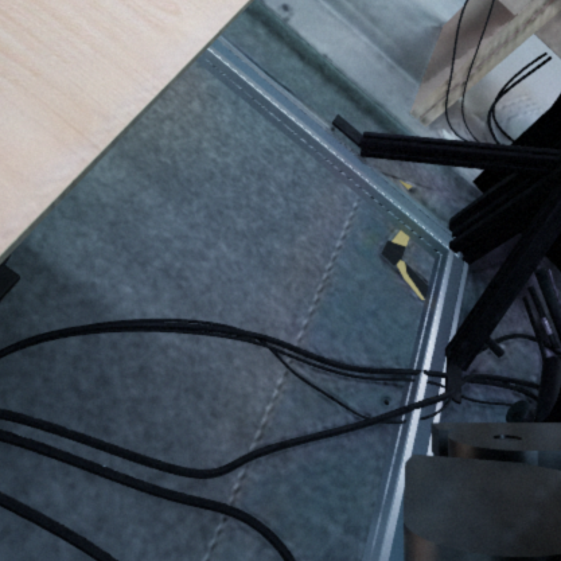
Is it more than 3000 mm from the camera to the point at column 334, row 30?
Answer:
Nope
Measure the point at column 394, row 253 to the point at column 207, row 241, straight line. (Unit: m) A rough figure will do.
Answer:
Straight-line distance, the point at column 394, row 253 to the point at column 207, row 241: 0.43 m.
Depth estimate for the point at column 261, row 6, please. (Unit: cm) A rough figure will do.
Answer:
The camera sees the point at column 261, row 6 at a depth of 151 cm.
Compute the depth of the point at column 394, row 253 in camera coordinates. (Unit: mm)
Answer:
In this image, the depth of the point at column 394, row 253 is roughly 1361 mm.
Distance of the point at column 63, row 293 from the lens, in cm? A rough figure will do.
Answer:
From the lens, the point at column 63, row 293 is about 92 cm away.
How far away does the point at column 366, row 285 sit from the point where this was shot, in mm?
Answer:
The point at column 366, row 285 sits 1271 mm from the camera.
